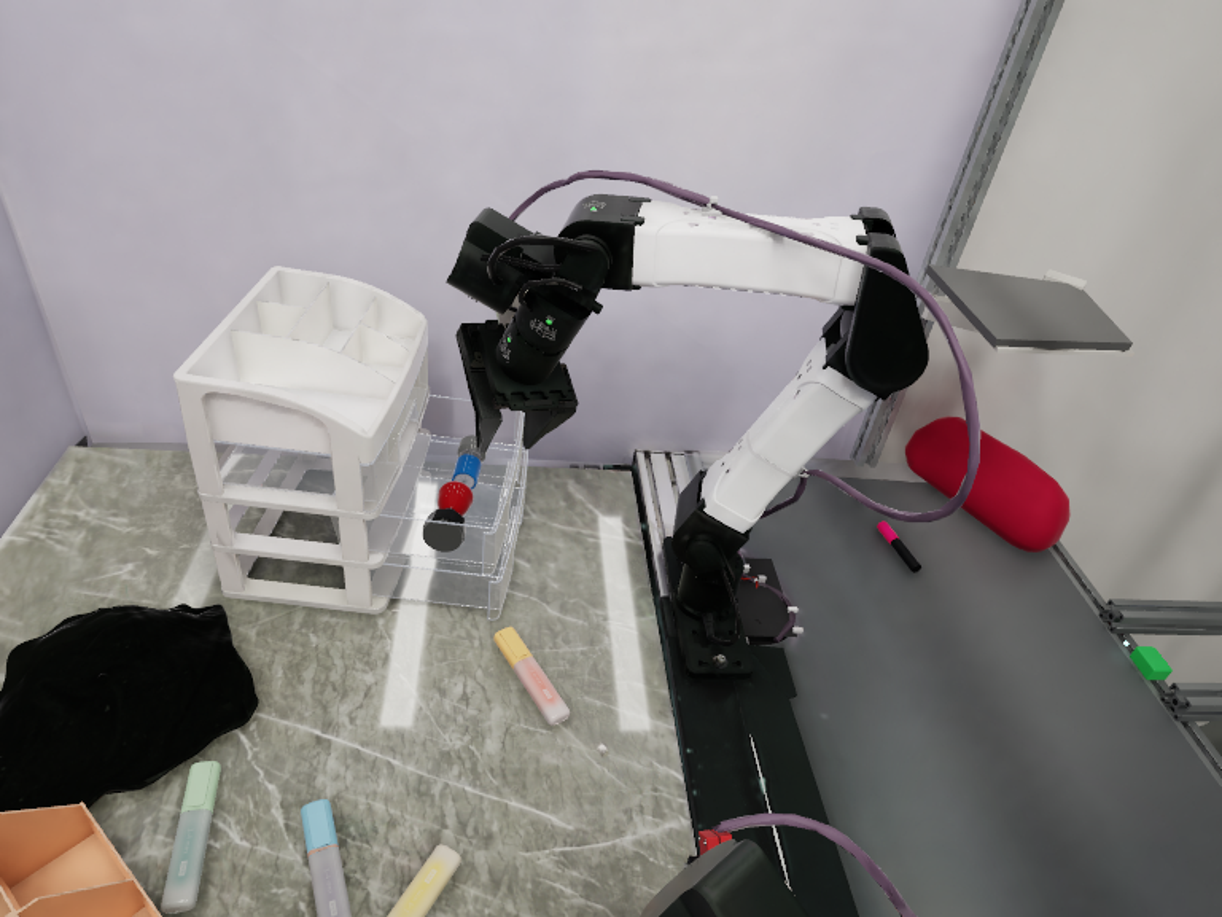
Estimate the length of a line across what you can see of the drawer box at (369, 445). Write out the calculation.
True span ~ 33.9 cm
Endpoints: (183, 424), (528, 463)
Span in the image = sqrt((528 - 183)**2 + (463 - 424)**2) = 347 px
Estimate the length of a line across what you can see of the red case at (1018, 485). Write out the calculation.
True span ~ 10.3 cm
Endpoints: (988, 527), (1035, 463)
Span in the image = sqrt((1035 - 988)**2 + (527 - 463)**2) = 79 px
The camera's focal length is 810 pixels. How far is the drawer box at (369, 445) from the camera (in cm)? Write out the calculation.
Distance from the camera = focal length * true span / span in the image = 810 * 33.9 / 347 = 79.1 cm
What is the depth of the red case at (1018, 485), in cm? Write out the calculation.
Distance from the camera = focal length * true span / span in the image = 810 * 10.3 / 79 = 105.6 cm
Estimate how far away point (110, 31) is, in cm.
77.0
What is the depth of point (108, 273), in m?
0.918
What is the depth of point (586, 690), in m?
0.803
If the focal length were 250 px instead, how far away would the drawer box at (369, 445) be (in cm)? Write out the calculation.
Distance from the camera = focal length * true span / span in the image = 250 * 33.9 / 347 = 24.4 cm
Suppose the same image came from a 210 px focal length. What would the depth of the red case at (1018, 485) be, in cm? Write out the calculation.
Distance from the camera = focal length * true span / span in the image = 210 * 10.3 / 79 = 27.4 cm
